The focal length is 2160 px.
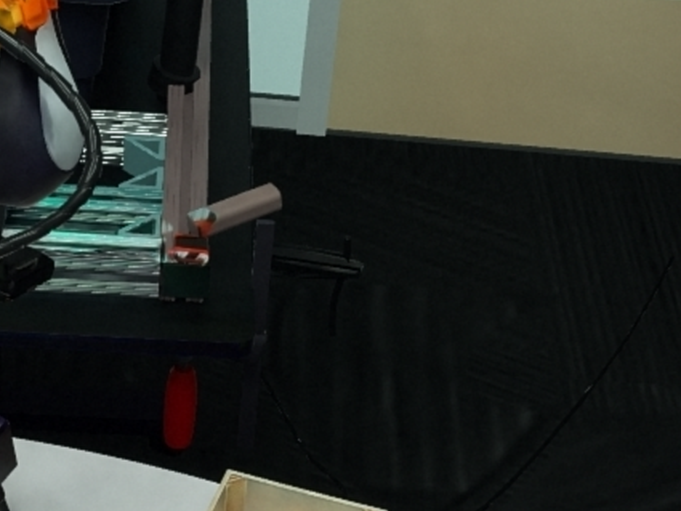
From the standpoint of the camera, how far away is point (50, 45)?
1.347 meters

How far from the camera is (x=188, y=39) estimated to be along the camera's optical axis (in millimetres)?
2012

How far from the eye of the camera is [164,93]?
2037 millimetres

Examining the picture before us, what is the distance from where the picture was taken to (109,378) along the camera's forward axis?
121.17 inches

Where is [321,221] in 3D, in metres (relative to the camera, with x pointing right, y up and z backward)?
(-0.031, 0.054, -3.472)

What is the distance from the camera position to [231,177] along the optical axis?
198.0 cm

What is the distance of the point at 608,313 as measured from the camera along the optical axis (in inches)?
131.51

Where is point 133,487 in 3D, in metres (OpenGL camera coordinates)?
(-0.168, -0.189, -1.760)

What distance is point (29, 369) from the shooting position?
3.077 meters

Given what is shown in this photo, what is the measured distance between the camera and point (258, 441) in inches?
117.92

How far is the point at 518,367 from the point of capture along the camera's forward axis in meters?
3.199

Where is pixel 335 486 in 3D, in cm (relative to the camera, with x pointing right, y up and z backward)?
(-0.6, -31.3, -293.2)
